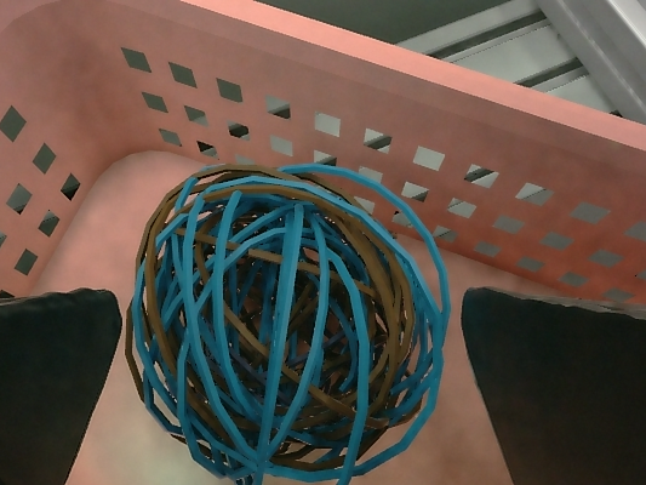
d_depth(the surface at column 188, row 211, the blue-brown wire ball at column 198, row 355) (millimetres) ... 21
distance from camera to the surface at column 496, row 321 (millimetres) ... 106
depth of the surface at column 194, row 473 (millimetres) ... 172
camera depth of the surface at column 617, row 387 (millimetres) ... 69
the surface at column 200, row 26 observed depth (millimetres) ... 142
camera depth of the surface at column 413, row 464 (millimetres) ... 177
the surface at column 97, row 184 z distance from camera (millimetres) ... 204
